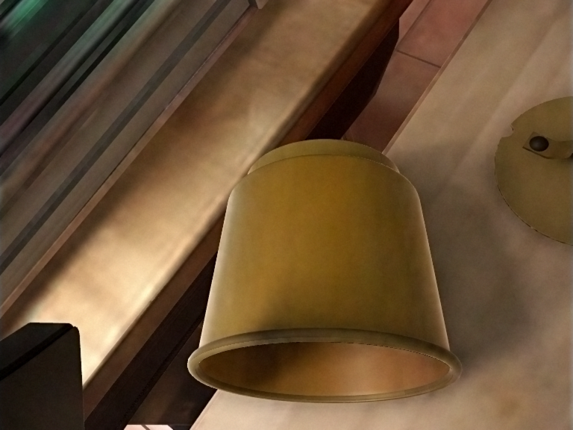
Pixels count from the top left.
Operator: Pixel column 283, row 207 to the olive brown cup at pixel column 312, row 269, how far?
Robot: 20 mm.
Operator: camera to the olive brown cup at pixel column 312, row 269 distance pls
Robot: 115 mm.
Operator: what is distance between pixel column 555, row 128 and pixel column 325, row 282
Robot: 120 mm.
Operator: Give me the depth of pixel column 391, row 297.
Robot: 114 mm.
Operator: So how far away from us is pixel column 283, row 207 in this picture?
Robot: 127 mm.
